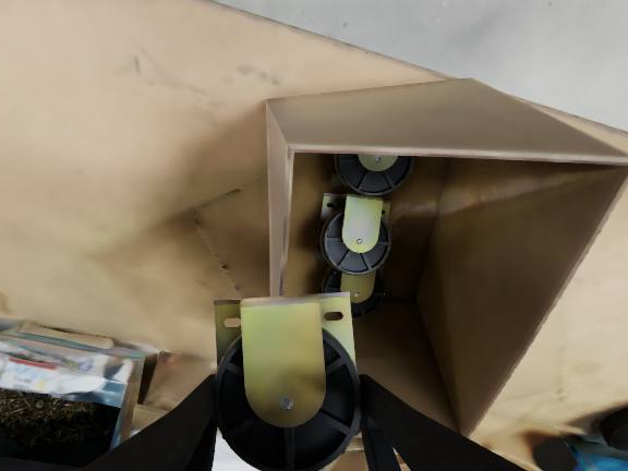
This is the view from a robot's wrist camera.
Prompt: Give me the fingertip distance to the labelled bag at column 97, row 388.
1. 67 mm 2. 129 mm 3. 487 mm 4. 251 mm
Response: 4

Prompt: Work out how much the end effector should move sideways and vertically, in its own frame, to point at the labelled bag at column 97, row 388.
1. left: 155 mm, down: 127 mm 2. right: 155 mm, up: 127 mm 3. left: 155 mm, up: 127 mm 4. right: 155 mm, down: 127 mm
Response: 1

